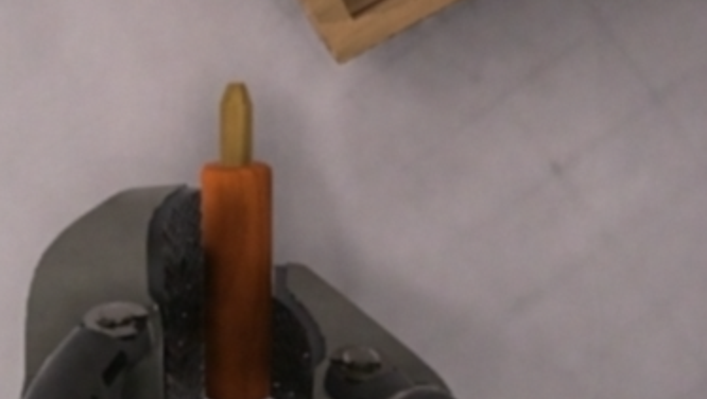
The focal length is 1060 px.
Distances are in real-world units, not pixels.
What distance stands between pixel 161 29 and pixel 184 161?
2.7cm

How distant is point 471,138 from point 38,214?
89mm

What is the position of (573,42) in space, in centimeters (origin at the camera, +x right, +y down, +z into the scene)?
(4.3, -3.1, 21.3)

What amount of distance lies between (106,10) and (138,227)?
6.3 cm

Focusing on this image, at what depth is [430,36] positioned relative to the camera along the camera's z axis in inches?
8.25

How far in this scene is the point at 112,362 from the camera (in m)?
0.138

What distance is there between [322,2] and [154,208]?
4.1 centimetres

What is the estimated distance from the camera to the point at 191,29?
0.203 metres

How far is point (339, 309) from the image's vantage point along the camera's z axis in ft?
0.580

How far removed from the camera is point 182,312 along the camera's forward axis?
172 mm

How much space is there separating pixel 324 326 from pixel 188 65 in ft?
0.210

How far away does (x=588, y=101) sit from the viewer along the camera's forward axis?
0.712 feet

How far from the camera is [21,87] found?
202 millimetres

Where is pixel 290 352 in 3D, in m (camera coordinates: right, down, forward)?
(-0.011, 0.026, 0.179)

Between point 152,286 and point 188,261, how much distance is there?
0.062 feet

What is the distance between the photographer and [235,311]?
0.189 metres

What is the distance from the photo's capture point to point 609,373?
9.20 inches

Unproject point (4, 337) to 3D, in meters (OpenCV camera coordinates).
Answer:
(-0.073, 0.029, 0.216)
